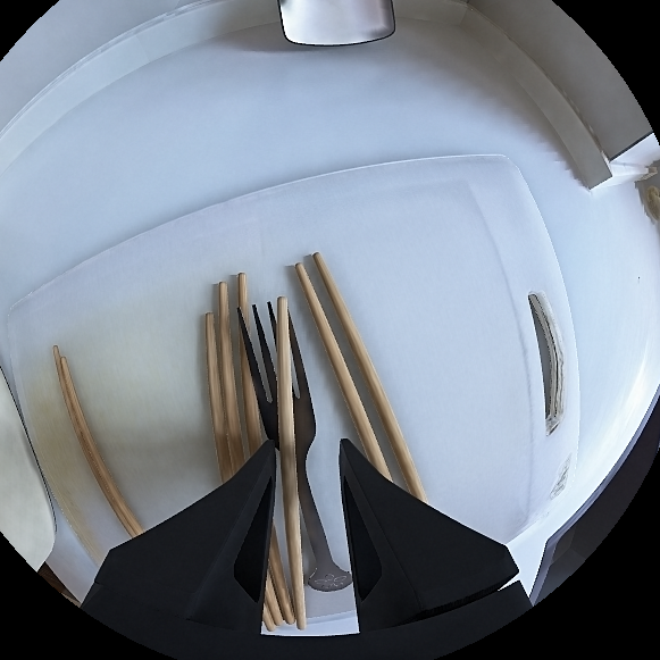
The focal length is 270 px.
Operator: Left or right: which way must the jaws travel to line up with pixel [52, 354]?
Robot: left
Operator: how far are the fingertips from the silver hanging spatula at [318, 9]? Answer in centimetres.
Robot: 29.1 cm
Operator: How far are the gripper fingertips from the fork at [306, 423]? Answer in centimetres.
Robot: 1.4 cm
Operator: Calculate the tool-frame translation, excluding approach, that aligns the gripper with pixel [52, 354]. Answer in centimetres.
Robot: 15.8 cm left and 2.1 cm up
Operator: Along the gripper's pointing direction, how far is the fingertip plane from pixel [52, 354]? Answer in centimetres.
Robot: 2.1 cm
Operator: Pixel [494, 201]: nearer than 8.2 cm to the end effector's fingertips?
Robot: no
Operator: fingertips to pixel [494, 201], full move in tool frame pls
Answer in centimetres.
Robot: 11.2 cm right, 10.8 cm up and 5.4 cm forward
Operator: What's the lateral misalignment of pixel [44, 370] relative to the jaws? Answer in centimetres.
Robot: 16.9 cm left
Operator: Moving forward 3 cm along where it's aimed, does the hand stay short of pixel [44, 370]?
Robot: no
